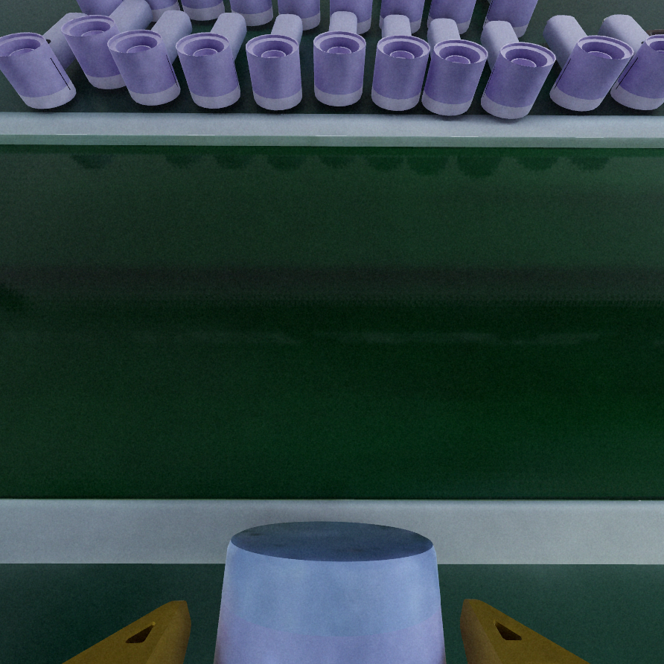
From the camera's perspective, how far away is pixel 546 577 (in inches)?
8.28

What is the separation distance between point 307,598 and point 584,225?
45.1cm

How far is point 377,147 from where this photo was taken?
415mm

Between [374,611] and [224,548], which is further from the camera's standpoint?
[224,548]

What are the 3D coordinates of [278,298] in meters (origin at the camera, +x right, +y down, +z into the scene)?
(-0.055, -0.032, 0.316)

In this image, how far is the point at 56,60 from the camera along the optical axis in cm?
40.0

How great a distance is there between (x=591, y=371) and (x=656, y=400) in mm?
56

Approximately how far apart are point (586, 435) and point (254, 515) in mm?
278

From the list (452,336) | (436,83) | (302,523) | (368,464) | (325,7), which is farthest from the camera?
(325,7)

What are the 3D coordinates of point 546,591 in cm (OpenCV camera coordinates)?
(14.5, 17.6, 20.7)

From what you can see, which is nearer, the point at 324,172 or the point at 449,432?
the point at 449,432

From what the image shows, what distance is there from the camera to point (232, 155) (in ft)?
1.327

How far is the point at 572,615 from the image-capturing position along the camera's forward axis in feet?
0.661

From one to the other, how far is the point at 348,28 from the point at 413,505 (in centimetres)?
58.1

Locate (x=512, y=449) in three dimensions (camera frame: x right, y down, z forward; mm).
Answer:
(149, 99, 258)

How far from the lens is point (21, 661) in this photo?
0.614ft

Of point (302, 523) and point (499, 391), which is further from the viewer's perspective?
point (499, 391)

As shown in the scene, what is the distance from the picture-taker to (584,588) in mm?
208

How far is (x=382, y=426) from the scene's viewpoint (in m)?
0.264

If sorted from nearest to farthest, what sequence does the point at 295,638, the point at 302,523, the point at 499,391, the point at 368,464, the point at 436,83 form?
the point at 295,638 < the point at 302,523 < the point at 368,464 < the point at 499,391 < the point at 436,83

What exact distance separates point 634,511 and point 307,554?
0.287 m

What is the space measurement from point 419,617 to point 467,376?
0.238 metres

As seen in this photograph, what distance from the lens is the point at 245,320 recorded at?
0.306 m
